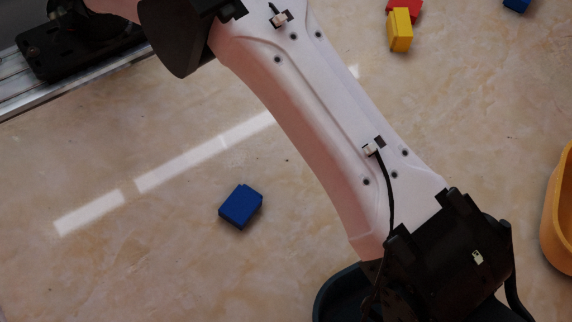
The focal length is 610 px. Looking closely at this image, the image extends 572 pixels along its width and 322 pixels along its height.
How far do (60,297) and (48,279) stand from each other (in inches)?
0.93

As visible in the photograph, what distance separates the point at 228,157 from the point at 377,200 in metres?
0.367

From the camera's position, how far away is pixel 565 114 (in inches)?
30.42

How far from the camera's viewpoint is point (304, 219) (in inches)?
26.81

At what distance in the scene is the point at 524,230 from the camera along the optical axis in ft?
2.275

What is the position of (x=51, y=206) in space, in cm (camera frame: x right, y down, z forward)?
(-25.5, 4.9, 66.8)

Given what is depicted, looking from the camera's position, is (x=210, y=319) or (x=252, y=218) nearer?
(x=210, y=319)

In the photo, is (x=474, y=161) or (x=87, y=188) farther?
(x=474, y=161)

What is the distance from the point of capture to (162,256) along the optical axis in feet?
2.133

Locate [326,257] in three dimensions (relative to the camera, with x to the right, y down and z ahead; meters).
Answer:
(0.044, 0.104, 0.662)

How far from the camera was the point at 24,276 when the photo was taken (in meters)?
0.630

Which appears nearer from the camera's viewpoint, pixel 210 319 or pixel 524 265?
pixel 210 319

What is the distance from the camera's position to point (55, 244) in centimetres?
64.8

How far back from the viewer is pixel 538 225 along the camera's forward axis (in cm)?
69.8

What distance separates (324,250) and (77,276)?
260 mm

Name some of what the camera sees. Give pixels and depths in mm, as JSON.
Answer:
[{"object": "yellow toy brick", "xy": [404, 34], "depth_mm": 773}, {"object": "small blue toy brick", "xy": [232, 208], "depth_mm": 664}]

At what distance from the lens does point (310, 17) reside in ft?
1.270

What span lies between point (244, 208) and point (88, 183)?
17.9 centimetres
